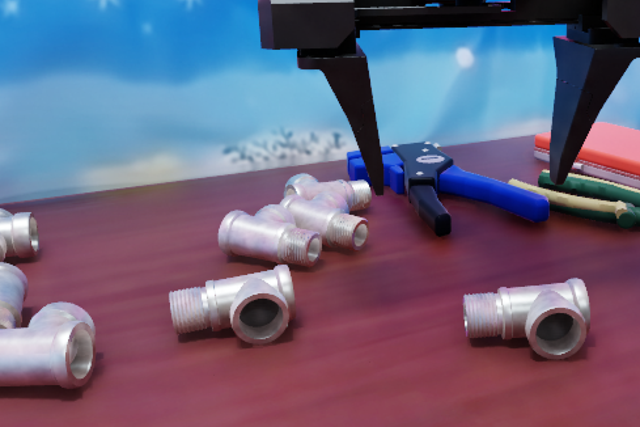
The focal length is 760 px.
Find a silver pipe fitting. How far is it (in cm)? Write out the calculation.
Position in the image: (560, 305)
Endpoints: (466, 331), (590, 315)
Span in pixels = √((590 - 466)² + (331 - 315)²) = 125 px
Physical span ≈ 5.4 cm
Distance from the camera = focal length × physical span / span in pixels = 760 × 5.4 / 125 = 32.8 cm
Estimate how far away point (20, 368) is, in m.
0.286
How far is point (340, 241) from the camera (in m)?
0.430
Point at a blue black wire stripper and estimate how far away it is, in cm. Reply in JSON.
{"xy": [432, 169], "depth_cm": 52.9}
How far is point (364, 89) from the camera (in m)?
0.325
